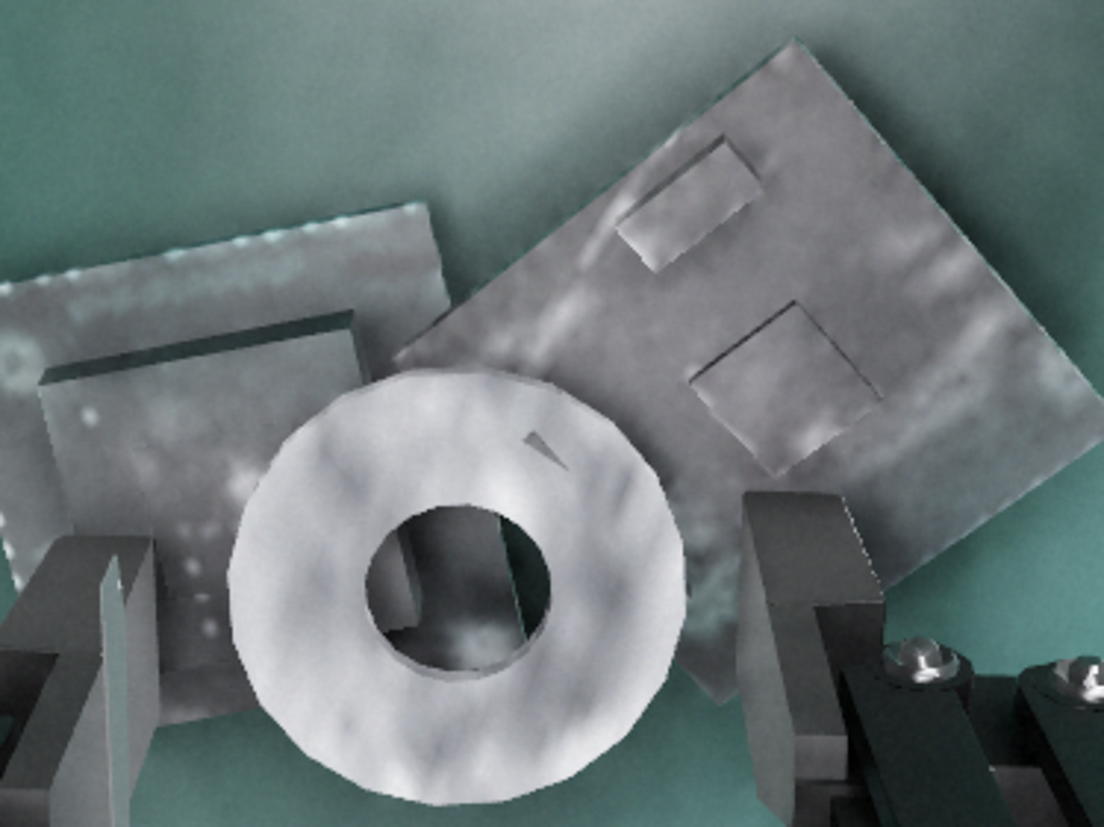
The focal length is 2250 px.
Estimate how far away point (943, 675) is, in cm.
13.8
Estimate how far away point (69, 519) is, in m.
0.174
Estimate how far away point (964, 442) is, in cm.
16.5
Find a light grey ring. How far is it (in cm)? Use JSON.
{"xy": [278, 578], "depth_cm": 16.5}
